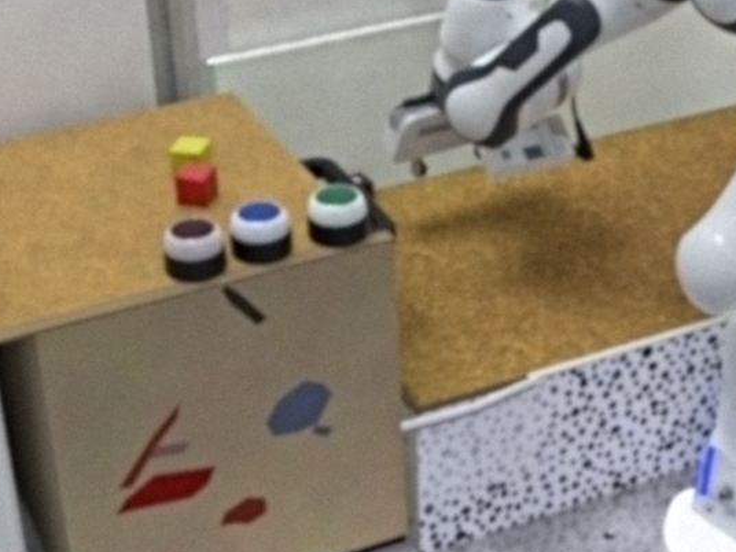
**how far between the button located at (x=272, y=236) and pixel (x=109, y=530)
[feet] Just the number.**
1.2

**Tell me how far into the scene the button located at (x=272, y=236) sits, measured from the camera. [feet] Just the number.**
5.8

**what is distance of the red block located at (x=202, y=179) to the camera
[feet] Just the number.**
6.1

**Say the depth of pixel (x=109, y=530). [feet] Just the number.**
6.0

